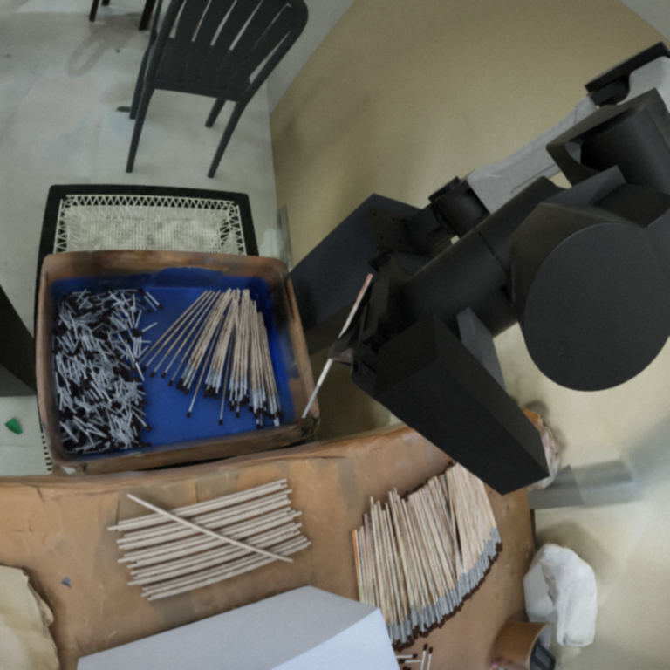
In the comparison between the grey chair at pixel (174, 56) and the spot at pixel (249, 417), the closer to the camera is the spot at pixel (249, 417).
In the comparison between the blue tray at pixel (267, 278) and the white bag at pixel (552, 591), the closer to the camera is the white bag.
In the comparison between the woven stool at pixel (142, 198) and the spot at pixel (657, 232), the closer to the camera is the spot at pixel (657, 232).
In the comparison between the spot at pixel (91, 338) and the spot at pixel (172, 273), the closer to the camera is the spot at pixel (91, 338).
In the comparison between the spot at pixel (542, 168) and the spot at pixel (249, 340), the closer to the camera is the spot at pixel (542, 168).
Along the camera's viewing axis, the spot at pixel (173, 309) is 53 centimeters out.
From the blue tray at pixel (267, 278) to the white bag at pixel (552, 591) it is 72 centimeters.
